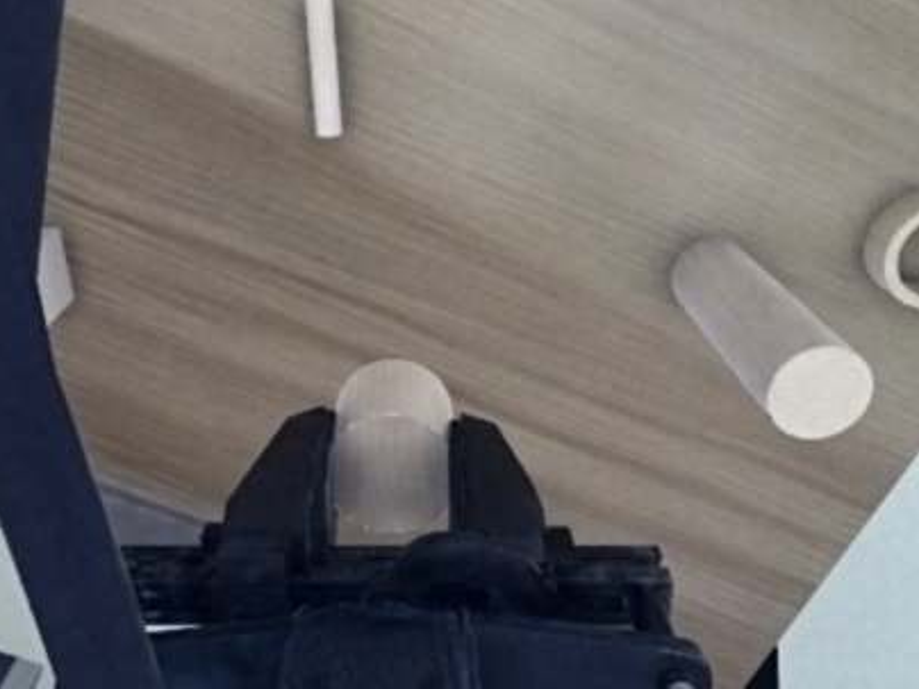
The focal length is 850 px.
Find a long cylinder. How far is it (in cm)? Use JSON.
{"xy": [833, 378], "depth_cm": 23.6}
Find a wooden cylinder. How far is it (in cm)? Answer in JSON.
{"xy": [401, 399], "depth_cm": 18.8}
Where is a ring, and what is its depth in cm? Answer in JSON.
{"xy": [881, 255], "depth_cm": 30.8}
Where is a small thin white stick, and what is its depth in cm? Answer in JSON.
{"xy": [324, 73], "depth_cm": 28.9}
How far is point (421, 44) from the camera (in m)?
0.295
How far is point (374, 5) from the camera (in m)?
0.291
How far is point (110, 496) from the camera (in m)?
0.348
